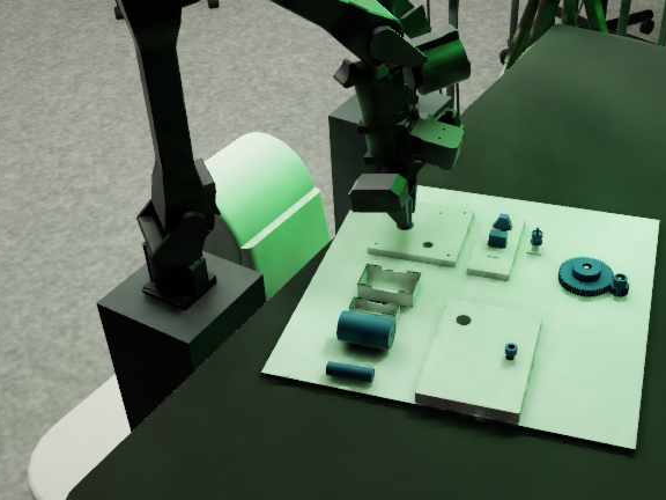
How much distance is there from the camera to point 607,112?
1.40 m

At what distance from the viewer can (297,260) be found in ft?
4.45

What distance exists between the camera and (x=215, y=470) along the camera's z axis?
90.2cm

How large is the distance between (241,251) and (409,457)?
470 millimetres

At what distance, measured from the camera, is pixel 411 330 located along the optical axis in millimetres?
1033

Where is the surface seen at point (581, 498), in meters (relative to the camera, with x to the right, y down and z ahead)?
(0.226, 0.226, 0.853)

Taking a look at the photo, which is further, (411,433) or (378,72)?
(378,72)

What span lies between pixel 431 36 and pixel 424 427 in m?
0.43

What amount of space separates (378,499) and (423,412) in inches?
4.54

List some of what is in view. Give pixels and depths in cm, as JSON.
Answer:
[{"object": "thick blue cylinder", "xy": [363, 324], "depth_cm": 99.9}, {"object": "thin blue cylinder", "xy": [345, 368], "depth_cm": 97.2}, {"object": "large blue gear", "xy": [591, 280], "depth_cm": 106.4}]

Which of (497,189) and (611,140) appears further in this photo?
(611,140)

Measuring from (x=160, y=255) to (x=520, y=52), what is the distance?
93.8cm

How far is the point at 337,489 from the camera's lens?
2.875 feet

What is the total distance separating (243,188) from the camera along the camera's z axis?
129.3cm

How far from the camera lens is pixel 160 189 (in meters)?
1.03

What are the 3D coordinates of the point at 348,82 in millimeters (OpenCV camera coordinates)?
(17, -183, 1032)

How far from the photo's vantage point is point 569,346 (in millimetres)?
1000

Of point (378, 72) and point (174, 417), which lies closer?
point (174, 417)
